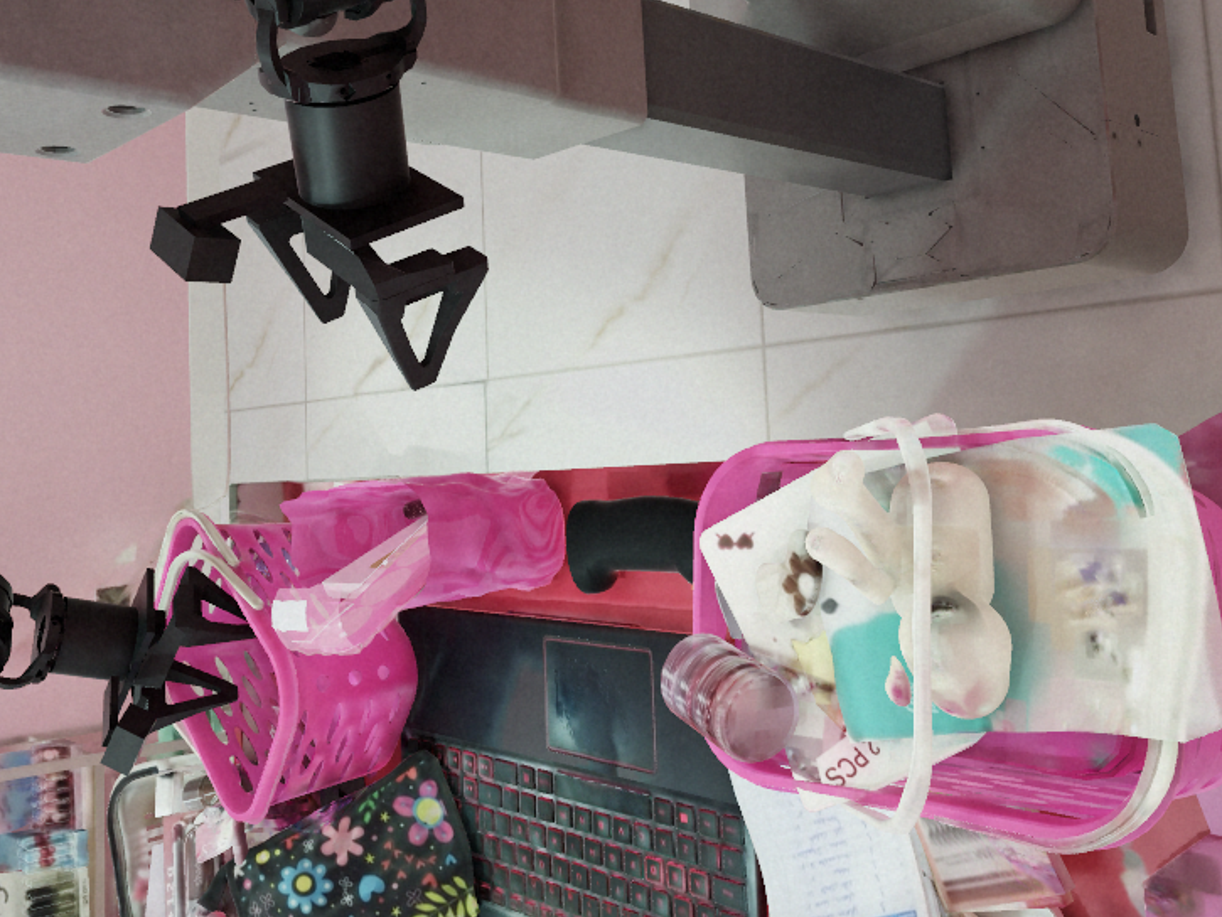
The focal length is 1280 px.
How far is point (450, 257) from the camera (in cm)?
64.1
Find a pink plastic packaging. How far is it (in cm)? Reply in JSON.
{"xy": [351, 626], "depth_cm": 81.6}
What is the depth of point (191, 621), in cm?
95.6
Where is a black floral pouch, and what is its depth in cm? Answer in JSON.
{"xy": [302, 911], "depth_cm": 96.7}
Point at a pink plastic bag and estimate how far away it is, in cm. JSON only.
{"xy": [496, 550], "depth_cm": 86.7}
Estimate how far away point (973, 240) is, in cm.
152.3
